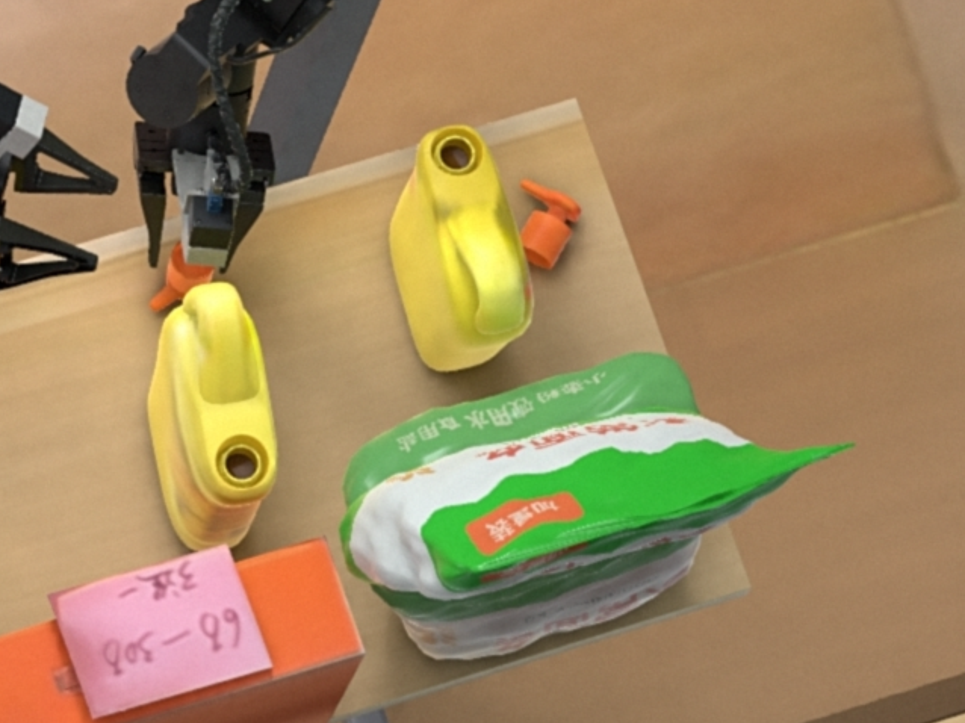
[request] How wide should I open the fingers to get around the pink price card at (179, 629)?
[reply] roughly 0.09 m
[request] Along its longest axis, how long is the pink price card at (179, 629)?
[reply] Around 0.13 m, longest side.
[request] Tell me the distance from the camera to the pink price card at (179, 629).
[reply] That's 4.20 m.
[request] Measure how far the pink price card at (179, 629) and the yellow bottle at (229, 387) are from each other.
[reply] I get 0.19 m.
